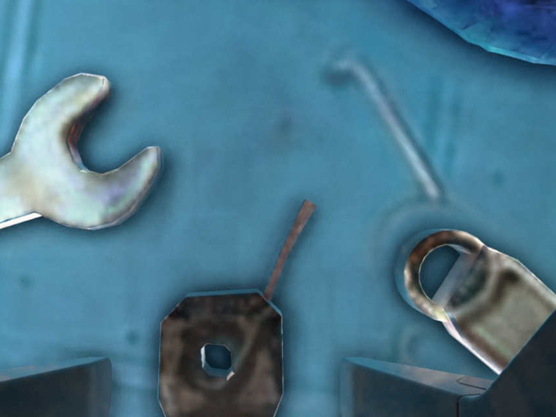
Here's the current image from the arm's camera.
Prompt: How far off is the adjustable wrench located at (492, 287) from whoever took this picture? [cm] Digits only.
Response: 10.4

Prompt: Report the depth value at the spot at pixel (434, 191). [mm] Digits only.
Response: 115

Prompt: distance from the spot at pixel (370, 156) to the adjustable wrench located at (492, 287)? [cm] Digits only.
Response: 3.6

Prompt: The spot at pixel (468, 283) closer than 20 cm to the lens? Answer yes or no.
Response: Yes

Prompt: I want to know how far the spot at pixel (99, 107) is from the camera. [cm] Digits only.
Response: 11.1

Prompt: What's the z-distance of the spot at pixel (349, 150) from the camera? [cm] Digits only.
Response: 11.4

